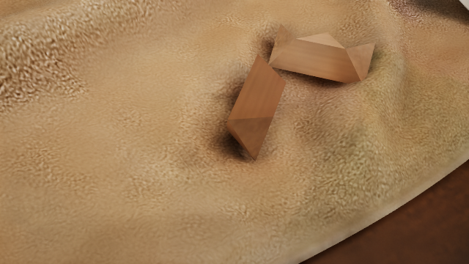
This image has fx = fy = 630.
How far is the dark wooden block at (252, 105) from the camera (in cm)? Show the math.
Physical size ~ 2.1 cm
Edge pixels: (236, 99), (273, 114)
Size in pixels = sqrt((273 - 236)**2 + (114 - 99)**2) = 40 px
Distance from the camera = focal length * physical size / size in pixels = 630 * 2.1 / 40 = 33.1 cm
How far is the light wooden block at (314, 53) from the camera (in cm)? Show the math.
Physical size ~ 5.9 cm
Edge pixels: (274, 45), (369, 64)
Size in pixels = sqrt((369 - 274)**2 + (64 - 45)**2) = 97 px
Distance from the camera = focal length * physical size / size in pixels = 630 * 5.9 / 97 = 38.3 cm
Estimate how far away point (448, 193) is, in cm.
35.6
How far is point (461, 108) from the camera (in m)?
0.392
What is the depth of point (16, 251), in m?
0.279
